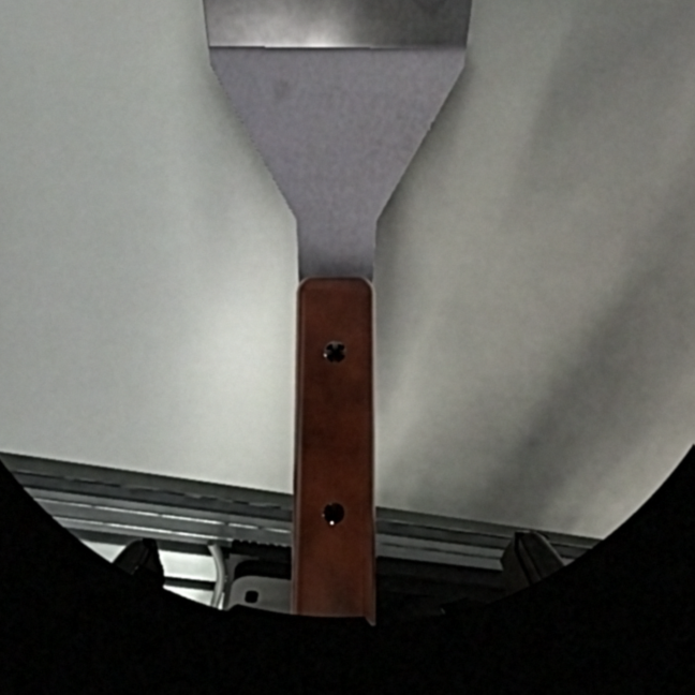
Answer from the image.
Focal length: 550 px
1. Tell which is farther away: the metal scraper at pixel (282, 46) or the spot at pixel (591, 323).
the spot at pixel (591, 323)
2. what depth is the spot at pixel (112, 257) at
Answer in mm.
182 millimetres
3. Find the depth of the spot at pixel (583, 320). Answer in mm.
199 millimetres
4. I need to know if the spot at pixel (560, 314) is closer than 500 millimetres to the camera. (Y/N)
Y
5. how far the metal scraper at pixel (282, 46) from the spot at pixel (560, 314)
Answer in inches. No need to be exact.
5 inches
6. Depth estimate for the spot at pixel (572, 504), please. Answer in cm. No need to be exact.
26 centimetres
